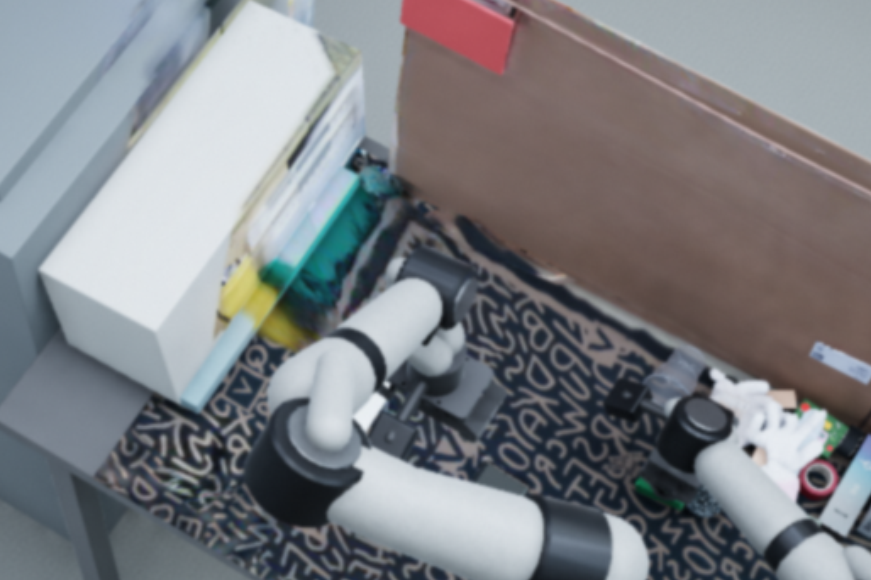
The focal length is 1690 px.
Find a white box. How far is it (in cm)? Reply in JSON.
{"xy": [134, 248], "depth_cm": 193.8}
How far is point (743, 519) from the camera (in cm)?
169.0
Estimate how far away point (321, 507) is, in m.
1.323
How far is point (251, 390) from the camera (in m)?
2.061
